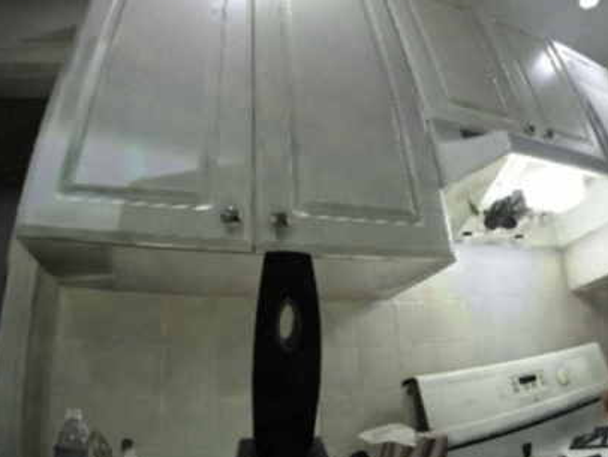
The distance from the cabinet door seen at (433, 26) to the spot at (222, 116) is 716 millimeters.
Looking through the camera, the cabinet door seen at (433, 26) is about 1020 millimeters away.
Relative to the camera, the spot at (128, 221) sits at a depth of 570 millimeters.
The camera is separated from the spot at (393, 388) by 908 millimeters.
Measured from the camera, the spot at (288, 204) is 660 millimeters away.
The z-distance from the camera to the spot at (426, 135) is 821 millimeters.
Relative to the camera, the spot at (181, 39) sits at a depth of 737 millimeters.
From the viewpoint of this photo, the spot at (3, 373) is 650 millimeters away.
